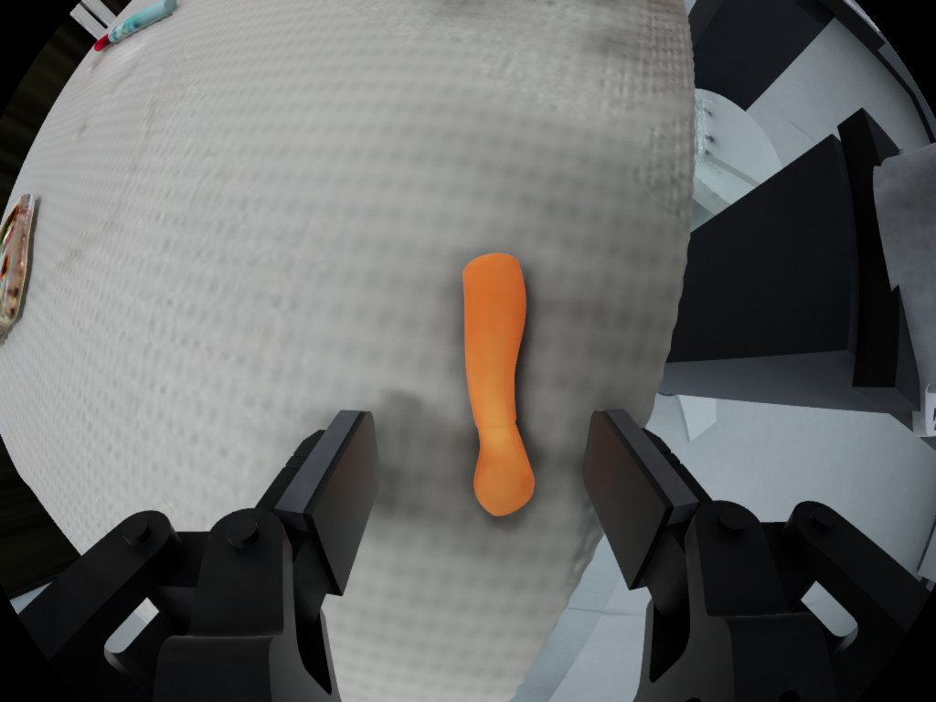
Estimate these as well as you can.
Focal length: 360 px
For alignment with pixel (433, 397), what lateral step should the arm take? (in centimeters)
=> left: 1.4 cm
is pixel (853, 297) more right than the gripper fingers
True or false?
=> true
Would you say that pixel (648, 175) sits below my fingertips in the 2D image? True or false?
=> false
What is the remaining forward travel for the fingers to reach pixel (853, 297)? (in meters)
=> around 0.036 m
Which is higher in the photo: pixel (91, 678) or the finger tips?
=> the finger tips
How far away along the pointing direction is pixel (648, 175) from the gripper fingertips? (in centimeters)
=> around 5.1 cm
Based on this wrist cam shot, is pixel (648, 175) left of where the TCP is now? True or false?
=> false
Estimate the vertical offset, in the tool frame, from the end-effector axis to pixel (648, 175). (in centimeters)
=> up: 7.4 cm
